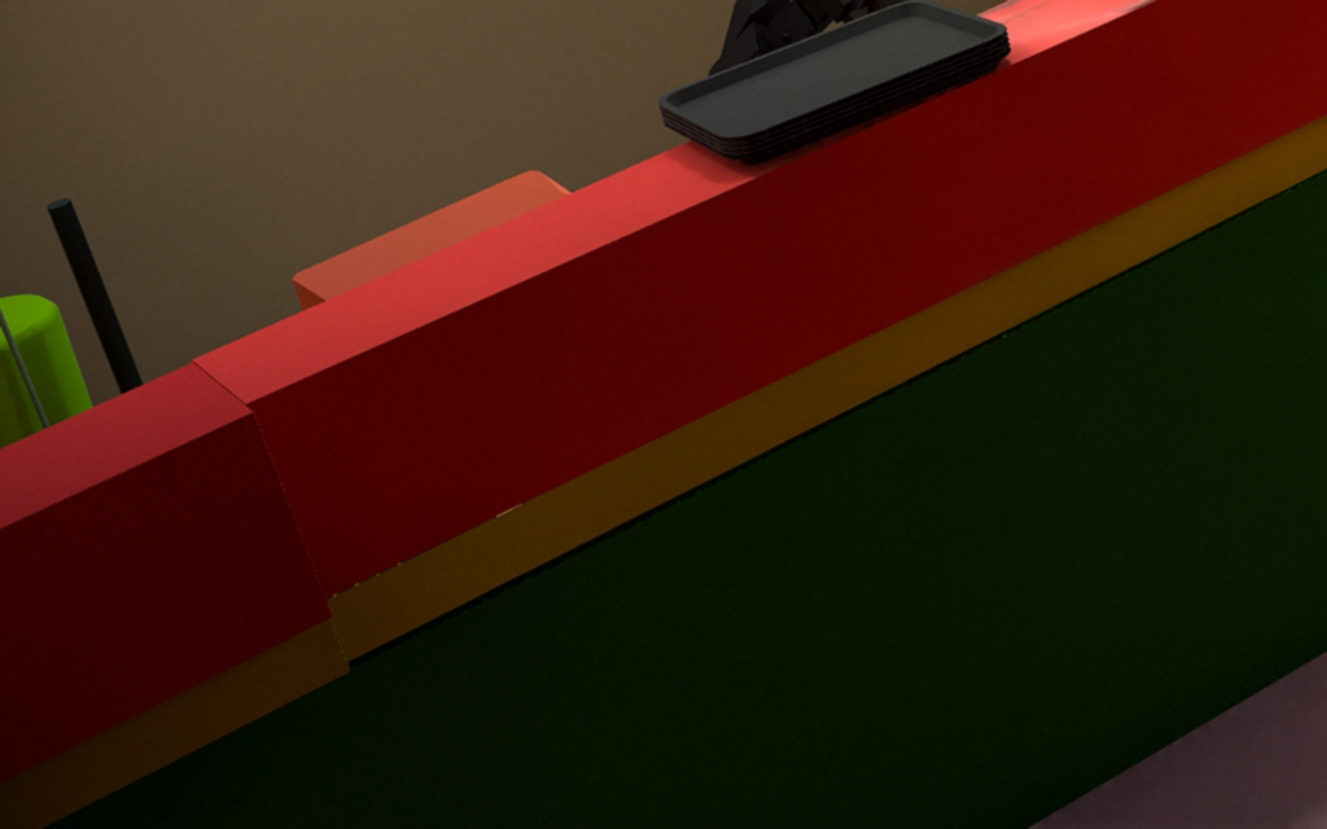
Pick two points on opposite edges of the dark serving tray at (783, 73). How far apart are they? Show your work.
True size: about 48.4 cm
Edges: (689, 122), (970, 13)
Size in pixels = sqrt((970 - 689)^2 + (122 - 13)^2) = 301 px
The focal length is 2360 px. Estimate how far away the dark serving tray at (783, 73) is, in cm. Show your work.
Distance from the camera = focal length * true size / size in pixels = 2360 * 48.4 / 301 = 379.5 cm
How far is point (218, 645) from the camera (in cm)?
317.6
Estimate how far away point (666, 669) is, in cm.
355.8
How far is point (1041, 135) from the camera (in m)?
3.611
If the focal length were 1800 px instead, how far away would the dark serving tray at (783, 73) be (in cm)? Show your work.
Distance from the camera = focal length * true size / size in pixels = 1800 * 48.4 / 301 = 289.4 cm
